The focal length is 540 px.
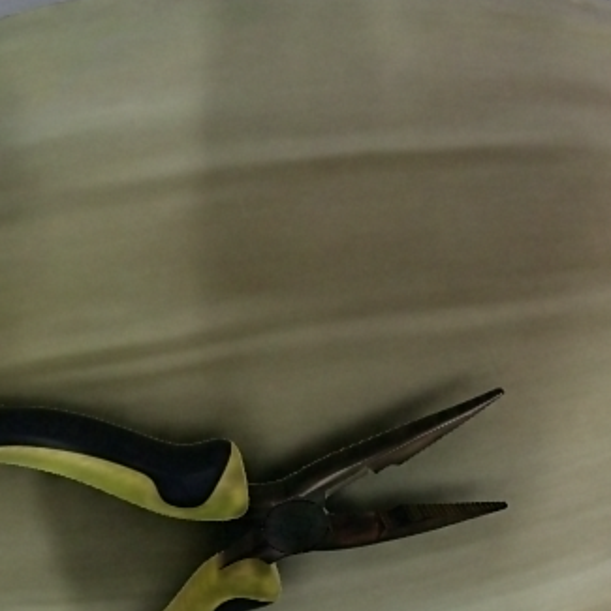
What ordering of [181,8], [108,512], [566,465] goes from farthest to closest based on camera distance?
1. [566,465]
2. [108,512]
3. [181,8]

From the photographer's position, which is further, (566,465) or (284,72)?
(566,465)

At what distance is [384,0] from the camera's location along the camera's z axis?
104 millimetres

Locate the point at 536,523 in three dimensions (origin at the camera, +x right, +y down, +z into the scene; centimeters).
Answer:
(7.3, 6.4, 14.6)

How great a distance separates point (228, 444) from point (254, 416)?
0.01 m

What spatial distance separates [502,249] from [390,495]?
6.8cm

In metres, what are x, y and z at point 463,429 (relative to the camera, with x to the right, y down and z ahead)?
(0.041, 0.031, 0.132)

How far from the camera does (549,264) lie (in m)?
0.13

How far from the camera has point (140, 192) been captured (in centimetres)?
10.4

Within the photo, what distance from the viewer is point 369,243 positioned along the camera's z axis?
4.56 inches

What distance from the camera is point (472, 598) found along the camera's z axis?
0.489ft

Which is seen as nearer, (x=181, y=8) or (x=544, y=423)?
(x=181, y=8)

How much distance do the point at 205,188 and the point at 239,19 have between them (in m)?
0.04

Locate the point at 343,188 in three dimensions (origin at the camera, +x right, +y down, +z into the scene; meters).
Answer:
(0.008, -0.025, 0.112)

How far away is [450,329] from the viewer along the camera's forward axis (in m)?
0.12

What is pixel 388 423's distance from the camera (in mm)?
127

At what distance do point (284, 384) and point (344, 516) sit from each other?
3.5cm

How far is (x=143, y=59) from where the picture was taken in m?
0.10

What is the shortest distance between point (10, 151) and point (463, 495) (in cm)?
14.0

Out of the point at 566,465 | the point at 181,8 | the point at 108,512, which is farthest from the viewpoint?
the point at 566,465

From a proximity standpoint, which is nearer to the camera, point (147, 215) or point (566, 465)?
point (147, 215)

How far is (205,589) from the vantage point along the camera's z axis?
11.3 cm

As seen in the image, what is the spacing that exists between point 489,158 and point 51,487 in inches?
5.11
